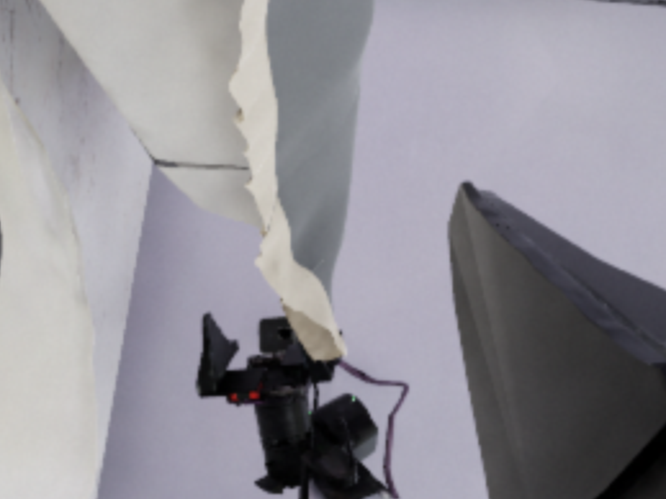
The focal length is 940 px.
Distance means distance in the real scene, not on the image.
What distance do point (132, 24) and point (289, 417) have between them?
552 mm

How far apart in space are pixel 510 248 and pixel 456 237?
0.104 feet

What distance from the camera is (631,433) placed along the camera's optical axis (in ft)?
0.285

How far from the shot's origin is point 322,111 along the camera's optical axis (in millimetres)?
598

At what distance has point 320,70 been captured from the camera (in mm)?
539

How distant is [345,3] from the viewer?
51.0 centimetres

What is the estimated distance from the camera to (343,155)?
69.7 centimetres

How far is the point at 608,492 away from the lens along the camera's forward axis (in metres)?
0.094

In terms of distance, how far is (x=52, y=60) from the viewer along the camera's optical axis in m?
0.754

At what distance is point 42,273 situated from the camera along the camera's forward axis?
0.542 m

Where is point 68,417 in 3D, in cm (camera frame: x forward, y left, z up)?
(58.6, 16.8, -10.7)

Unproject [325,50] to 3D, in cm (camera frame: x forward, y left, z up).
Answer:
(52.7, 0.5, 11.2)

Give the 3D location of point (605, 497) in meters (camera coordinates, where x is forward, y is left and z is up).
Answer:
(0.095, -0.027, -0.024)

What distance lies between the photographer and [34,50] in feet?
2.345
